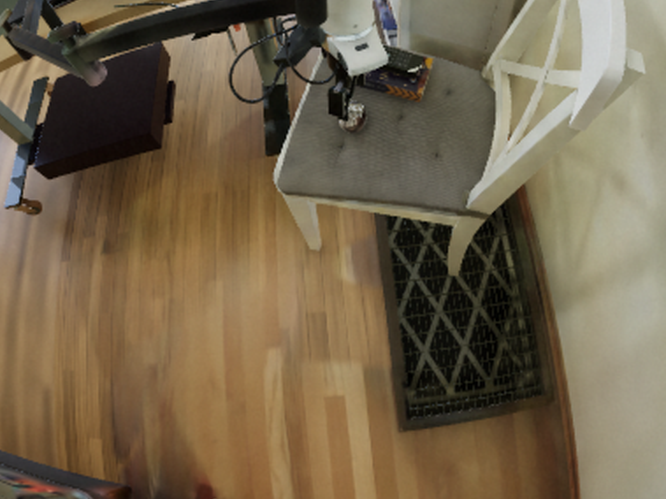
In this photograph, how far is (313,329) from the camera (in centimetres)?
120.2

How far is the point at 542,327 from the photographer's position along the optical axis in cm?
111.9

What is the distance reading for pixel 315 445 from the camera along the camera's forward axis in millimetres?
1099

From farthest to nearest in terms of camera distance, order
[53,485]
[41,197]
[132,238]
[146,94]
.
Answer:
[41,197], [132,238], [146,94], [53,485]

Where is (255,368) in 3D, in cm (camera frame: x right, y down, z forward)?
(-22.6, 34.3, 118.4)

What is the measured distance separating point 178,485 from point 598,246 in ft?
4.31

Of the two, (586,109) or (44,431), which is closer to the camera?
(586,109)

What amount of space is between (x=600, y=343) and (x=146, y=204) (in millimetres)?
1448

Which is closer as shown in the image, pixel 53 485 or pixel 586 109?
pixel 586 109

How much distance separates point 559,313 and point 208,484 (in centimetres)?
113.1

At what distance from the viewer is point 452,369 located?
113.1cm

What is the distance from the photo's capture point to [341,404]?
3.697 ft

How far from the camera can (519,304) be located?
3.814 feet

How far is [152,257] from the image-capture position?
52.33 inches

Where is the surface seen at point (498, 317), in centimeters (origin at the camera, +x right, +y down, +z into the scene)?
(47.6, 20.4, 116.0)

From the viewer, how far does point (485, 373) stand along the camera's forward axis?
111.5 centimetres

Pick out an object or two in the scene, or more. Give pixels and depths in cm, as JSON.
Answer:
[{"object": "white chair", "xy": [596, 4], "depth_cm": 39.7}, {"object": "paperback book", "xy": [403, 83], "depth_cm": 81.8}]

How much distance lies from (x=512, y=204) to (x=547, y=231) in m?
0.17
